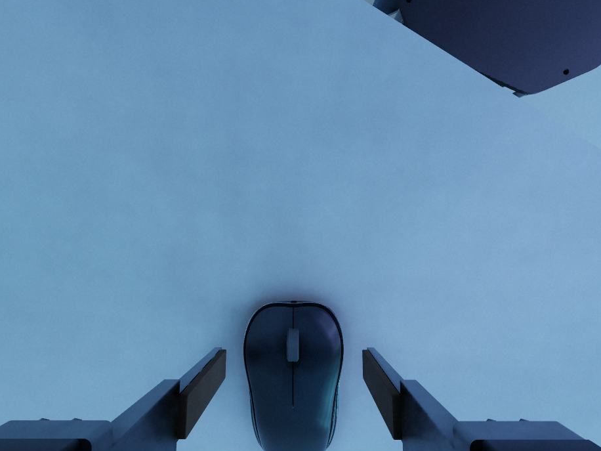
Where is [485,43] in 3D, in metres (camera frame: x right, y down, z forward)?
(0.402, -0.392, 0.536)

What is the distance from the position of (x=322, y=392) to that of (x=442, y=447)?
8.1cm

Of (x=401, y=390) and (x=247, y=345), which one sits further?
(x=247, y=345)

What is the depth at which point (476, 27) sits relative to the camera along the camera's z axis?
533 mm

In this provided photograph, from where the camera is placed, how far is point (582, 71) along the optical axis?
0.540m

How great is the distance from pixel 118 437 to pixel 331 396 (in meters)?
0.104

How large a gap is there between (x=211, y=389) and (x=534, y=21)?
854 mm

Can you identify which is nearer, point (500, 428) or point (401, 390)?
point (500, 428)

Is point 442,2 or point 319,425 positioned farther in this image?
point 442,2

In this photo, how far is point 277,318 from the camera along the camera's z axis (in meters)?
0.139

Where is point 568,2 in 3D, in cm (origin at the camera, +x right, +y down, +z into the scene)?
(57.0, -47.2, 52.5)

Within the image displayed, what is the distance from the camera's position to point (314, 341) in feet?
0.441

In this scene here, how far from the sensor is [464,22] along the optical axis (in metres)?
0.532

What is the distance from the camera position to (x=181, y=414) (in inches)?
3.50

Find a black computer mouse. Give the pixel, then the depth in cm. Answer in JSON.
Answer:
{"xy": [310, 359], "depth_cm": 13.2}

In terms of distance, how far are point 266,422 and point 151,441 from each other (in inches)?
3.00

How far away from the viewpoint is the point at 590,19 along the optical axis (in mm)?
528

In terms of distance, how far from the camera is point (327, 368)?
0.435 feet
